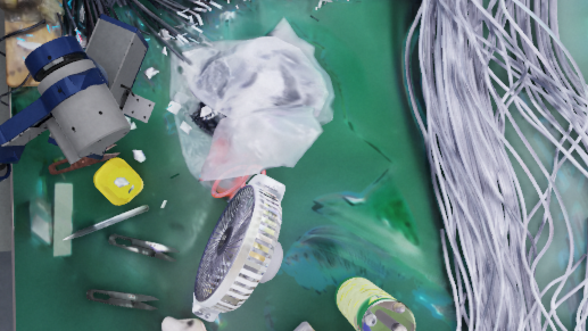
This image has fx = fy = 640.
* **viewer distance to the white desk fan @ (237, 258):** 74.0 cm.
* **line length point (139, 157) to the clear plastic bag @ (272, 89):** 22.2 cm.
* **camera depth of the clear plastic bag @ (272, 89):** 94.5 cm.
